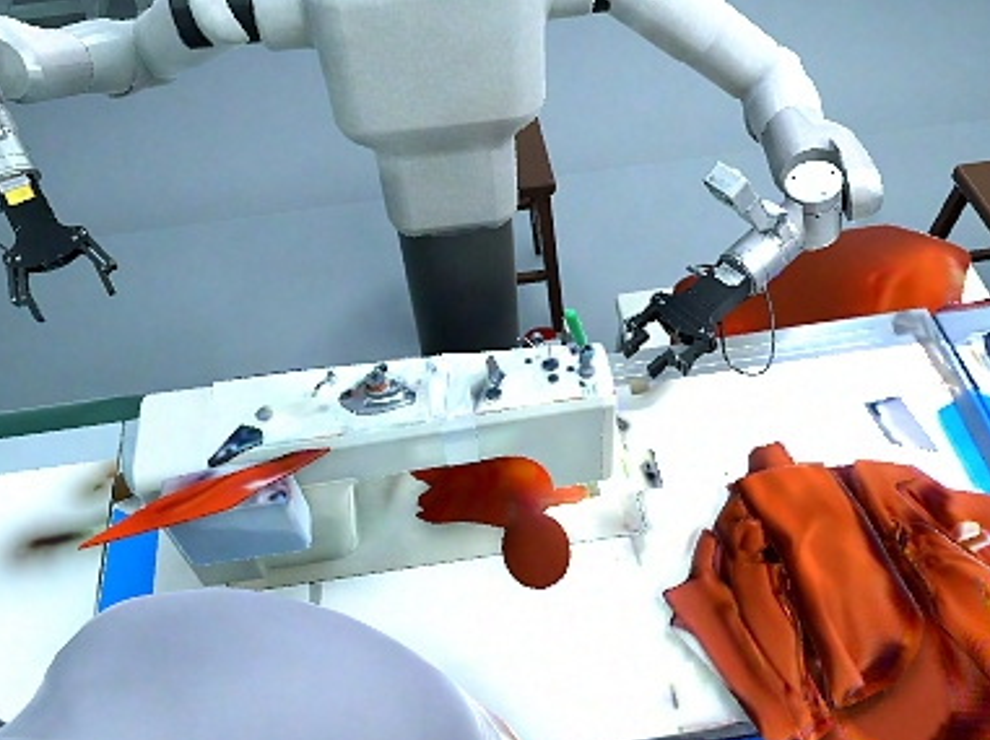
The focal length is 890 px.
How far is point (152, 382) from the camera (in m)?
2.259
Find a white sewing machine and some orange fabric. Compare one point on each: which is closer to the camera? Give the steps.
White sewing machine: at (315, 525), depth ≈ 100.6 cm
Orange fabric: at (879, 634), depth ≈ 88.8 cm
Comparison: 88.8 < 100.6
Closer to the camera: orange fabric
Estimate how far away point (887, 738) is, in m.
0.869
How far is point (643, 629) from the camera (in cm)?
99.4
